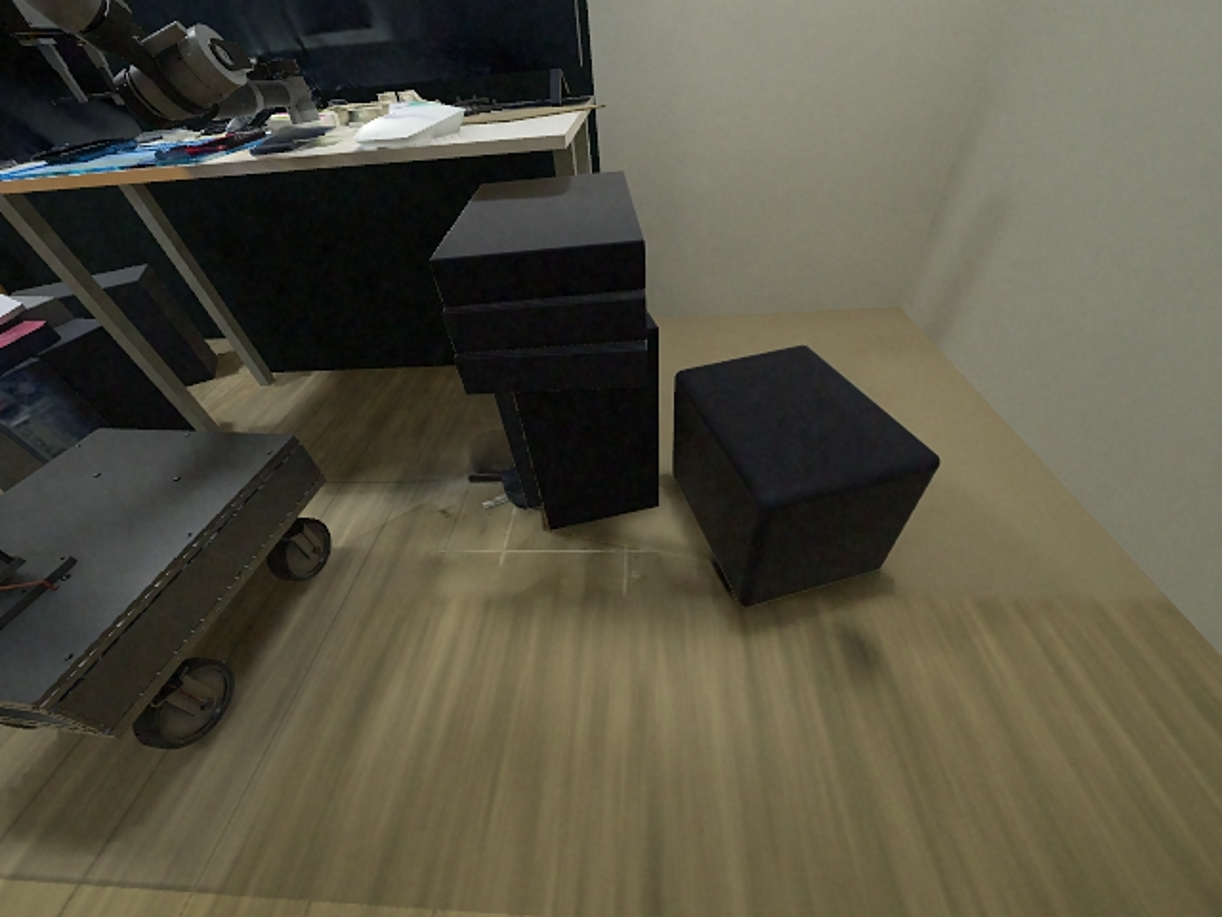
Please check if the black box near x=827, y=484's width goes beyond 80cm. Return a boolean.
False
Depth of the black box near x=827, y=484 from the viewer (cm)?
78.3cm.
